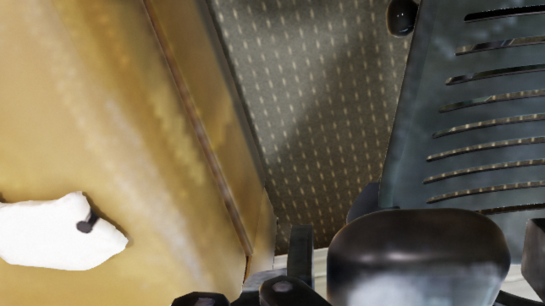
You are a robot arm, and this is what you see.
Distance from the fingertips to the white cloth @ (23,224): 43.3 cm.
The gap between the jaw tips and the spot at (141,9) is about 44.5 cm.
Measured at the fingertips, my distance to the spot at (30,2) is 37.9 cm.
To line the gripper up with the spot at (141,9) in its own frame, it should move 21.2 cm left and 8.0 cm up.
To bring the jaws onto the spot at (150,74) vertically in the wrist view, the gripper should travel 1.7 cm up.
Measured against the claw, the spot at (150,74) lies left.
